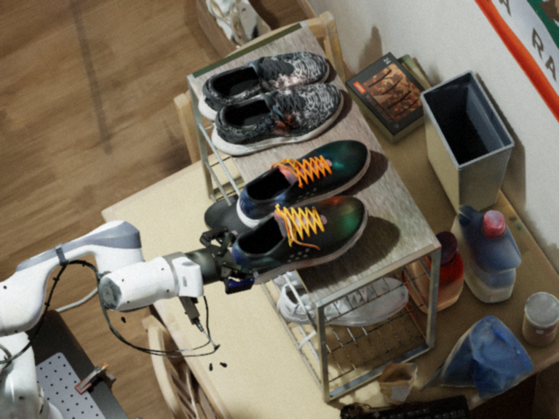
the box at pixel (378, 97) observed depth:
5.06 m
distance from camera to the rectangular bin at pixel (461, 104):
4.85 m
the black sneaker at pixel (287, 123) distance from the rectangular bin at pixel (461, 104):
0.69 m
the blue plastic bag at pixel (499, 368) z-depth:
4.69 m
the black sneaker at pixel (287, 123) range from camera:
4.31 m
